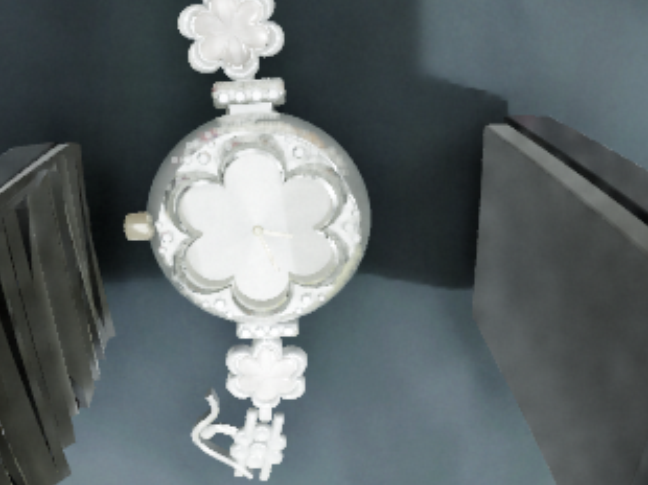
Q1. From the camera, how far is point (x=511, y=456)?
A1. Roughly 0.109 m.

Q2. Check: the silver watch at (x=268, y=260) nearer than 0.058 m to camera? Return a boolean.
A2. false

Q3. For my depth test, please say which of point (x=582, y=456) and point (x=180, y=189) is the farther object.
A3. It's point (x=180, y=189).

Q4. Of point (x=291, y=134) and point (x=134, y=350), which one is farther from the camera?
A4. Point (x=134, y=350) is further away.

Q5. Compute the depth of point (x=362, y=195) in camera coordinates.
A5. It's about 0.080 m away.

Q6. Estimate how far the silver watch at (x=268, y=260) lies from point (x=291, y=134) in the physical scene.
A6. Around 0.017 m.

